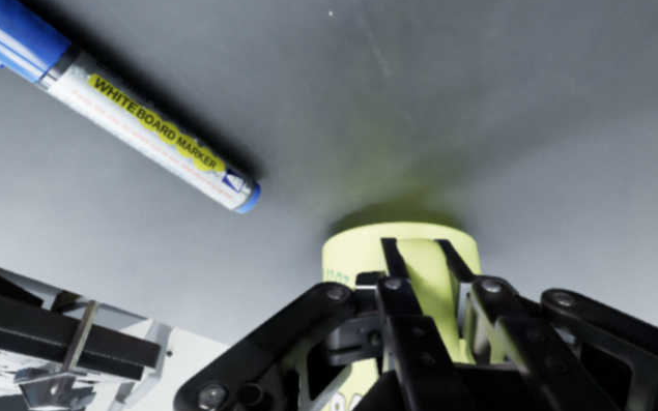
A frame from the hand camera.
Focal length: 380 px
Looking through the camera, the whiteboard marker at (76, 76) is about 11 cm away.
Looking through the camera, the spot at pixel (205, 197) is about 19 cm away.
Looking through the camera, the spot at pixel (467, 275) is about 14 cm away.
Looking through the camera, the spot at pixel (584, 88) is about 13 cm away.
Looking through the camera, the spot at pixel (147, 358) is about 43 cm away.
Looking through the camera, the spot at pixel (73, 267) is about 27 cm away.
